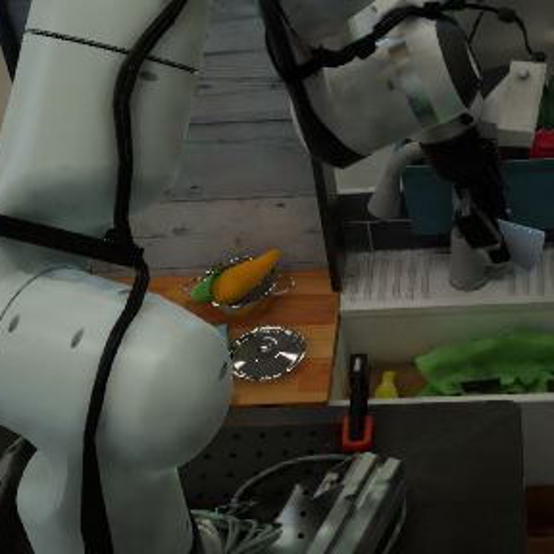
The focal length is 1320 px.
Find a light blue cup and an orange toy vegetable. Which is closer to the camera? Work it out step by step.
Light blue cup: pixel (533, 241), depth ≈ 146.0 cm
Orange toy vegetable: pixel (254, 272), depth ≈ 166.2 cm
Depths: 146.0 < 166.2
Closer to the camera: light blue cup
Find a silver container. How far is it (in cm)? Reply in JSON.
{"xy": [256, 302], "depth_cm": 164.6}
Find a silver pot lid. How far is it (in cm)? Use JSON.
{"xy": [289, 349], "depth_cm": 160.5}
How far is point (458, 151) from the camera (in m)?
1.369
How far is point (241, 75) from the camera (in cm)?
155.1
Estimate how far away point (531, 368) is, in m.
1.644
